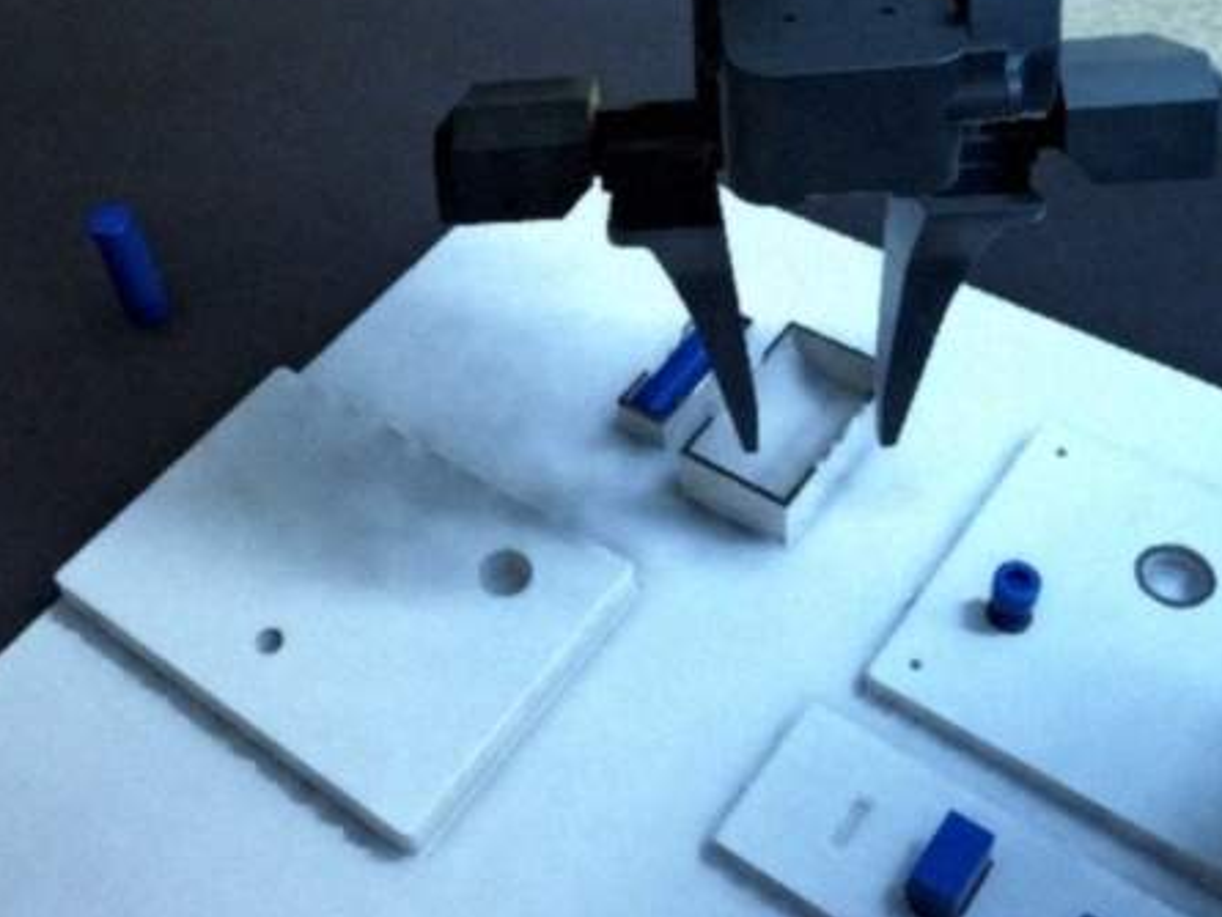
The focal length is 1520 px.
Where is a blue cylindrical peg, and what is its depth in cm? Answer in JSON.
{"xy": [113, 223], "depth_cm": 54.0}
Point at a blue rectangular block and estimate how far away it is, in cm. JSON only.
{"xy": [967, 841], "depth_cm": 37.5}
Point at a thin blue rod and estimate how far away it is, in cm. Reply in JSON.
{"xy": [682, 374], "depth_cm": 49.9}
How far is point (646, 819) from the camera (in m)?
0.415
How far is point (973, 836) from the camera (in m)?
0.376
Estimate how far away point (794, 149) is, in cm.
30.8
